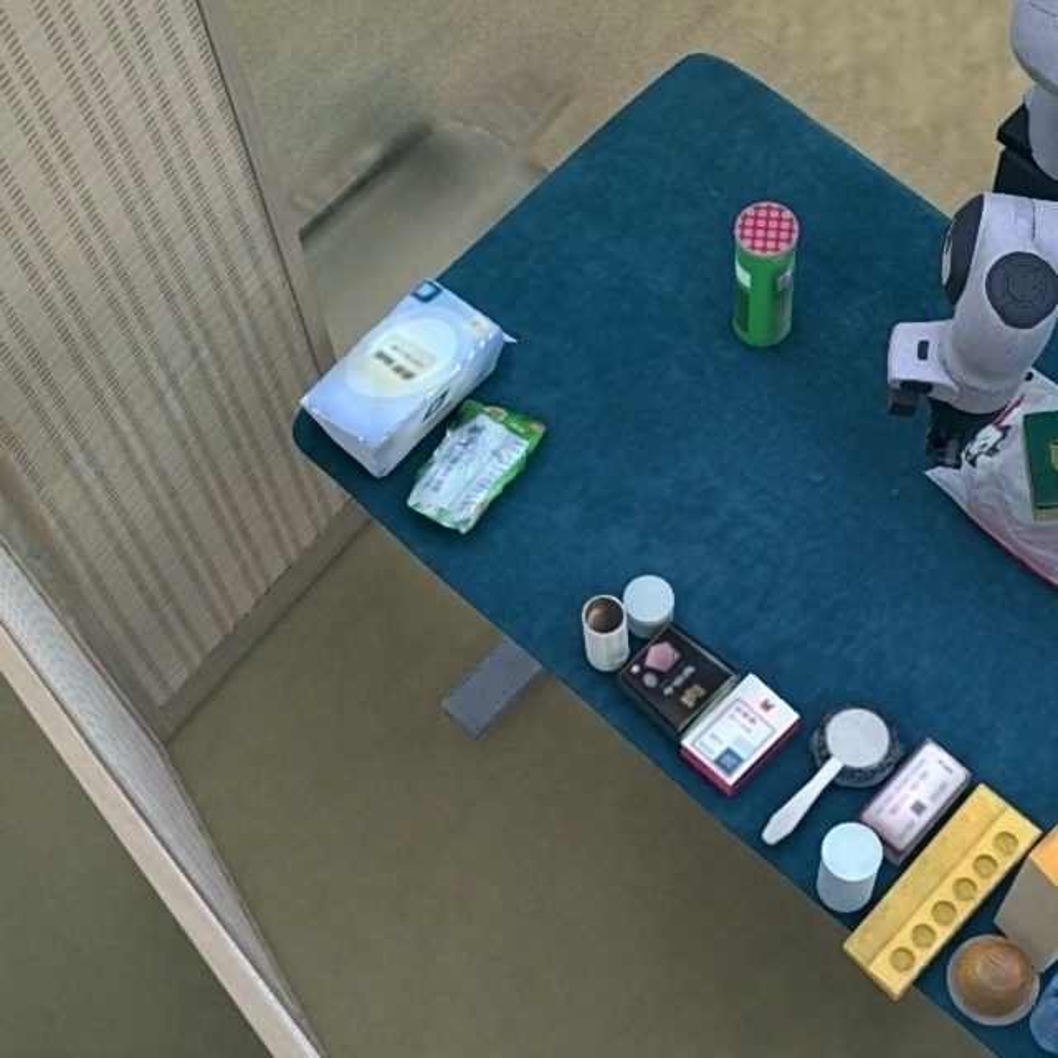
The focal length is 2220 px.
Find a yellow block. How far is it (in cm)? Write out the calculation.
Pixel: (919, 905)
Edge pixels: (868, 975), (1013, 806)
Size in the image = √((1013 − 868)² + (975 − 806)²) = 223 px
Actual size ≈ 22.6 cm
Distance from the camera = focal length × actual size / size in the image = 2220 × 22.6 / 223 = 225.0 cm
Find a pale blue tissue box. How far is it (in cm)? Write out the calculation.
Pixel: (392, 374)
Edge pixels: (337, 442), (474, 308)
Size in the image = √((474 − 337)² + (442 − 308)²) = 192 px
Actual size ≈ 20.7 cm
Distance from the camera = focal length × actual size / size in the image = 2220 × 20.7 / 192 = 239.3 cm
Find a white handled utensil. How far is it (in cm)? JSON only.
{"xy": [865, 752], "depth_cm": 225.1}
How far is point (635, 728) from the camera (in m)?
2.313
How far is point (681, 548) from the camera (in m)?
2.394
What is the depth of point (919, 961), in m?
2.168
